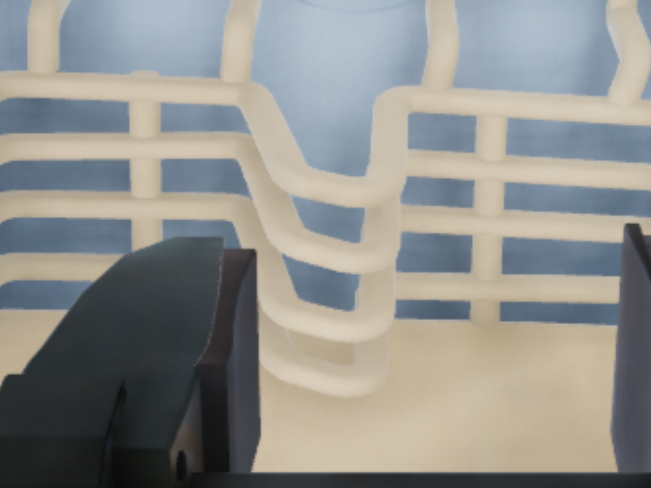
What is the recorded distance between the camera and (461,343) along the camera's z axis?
8.84 inches

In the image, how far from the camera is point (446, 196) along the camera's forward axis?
24.4 centimetres

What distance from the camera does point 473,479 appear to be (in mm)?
135

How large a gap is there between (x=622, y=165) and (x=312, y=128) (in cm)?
4.8

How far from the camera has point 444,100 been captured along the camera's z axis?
213 mm

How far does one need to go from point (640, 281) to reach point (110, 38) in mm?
105

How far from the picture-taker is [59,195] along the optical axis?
22.2 centimetres

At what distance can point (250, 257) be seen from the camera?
0.164 m

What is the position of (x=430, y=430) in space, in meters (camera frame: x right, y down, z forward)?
(0.014, 0.024, 0.208)

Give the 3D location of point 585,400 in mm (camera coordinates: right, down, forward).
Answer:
(35, 21, 214)

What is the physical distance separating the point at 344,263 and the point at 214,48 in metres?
0.054

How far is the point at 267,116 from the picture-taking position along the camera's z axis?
0.678 feet

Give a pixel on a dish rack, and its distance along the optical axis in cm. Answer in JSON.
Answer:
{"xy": [399, 420], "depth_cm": 21.0}

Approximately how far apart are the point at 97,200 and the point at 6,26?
3.3 cm

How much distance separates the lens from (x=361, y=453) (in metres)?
0.204
